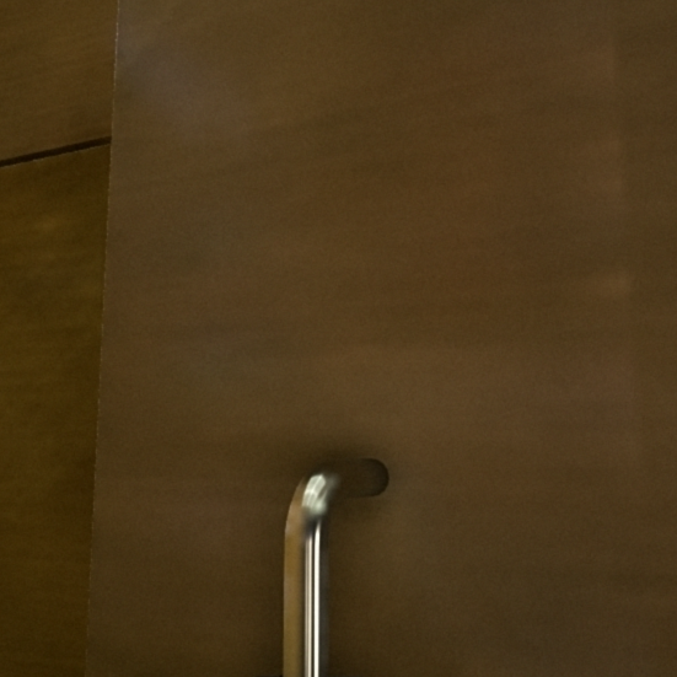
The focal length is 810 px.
1. How far from the camera would you say the spot at pixel <580, 263> is?
~16.1 centimetres.
2. What is the direct line distance between the spot at pixel <93, 366> and the spot at pixel <580, 263>?
~31.4 centimetres.
3. The spot at pixel <187, 407> further away than the spot at pixel <93, 366>? Write 1 for yes and 0 for no.
0
4. How far apart, point to point, are the spot at pixel <187, 407> and the spot at pixel <98, 579>?
~4.9 centimetres.
